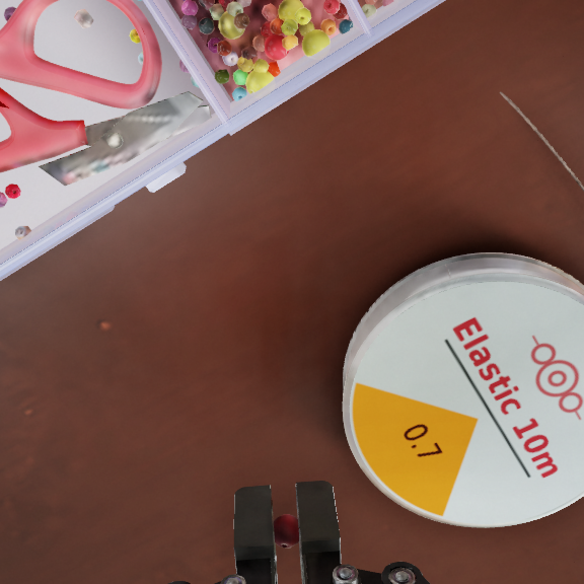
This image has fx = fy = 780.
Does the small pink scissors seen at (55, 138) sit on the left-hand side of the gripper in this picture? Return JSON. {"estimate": true}
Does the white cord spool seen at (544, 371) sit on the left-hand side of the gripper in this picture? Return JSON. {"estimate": false}
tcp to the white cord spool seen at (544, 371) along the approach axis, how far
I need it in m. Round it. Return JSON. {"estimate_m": 0.01}
